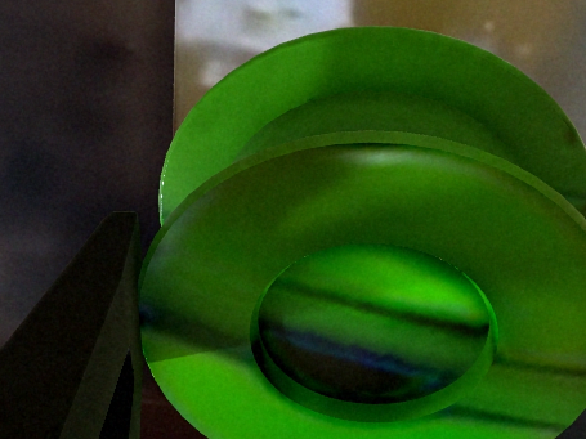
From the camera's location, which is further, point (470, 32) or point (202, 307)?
point (470, 32)

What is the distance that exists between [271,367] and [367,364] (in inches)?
0.42

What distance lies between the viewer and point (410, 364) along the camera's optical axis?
12.9 centimetres

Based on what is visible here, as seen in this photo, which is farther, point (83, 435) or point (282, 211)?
point (282, 211)

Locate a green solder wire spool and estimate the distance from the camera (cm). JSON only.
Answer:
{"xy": [405, 346], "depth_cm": 12.8}

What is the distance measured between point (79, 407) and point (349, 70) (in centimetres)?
5.4

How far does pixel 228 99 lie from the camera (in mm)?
130

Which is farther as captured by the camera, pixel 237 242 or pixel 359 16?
pixel 359 16

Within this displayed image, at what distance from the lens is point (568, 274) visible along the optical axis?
11.7 cm

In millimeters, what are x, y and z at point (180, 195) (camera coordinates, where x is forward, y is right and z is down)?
(139, -13, -3)

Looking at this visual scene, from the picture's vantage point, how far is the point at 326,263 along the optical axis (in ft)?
0.398

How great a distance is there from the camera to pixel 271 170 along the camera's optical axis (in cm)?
11.2

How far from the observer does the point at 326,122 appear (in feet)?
0.408

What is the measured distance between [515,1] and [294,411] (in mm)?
77

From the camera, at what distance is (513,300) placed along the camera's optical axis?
12.0 cm

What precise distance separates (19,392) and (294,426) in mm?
53

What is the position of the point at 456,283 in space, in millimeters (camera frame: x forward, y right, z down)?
(122, 17, 7)

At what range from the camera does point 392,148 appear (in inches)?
4.31
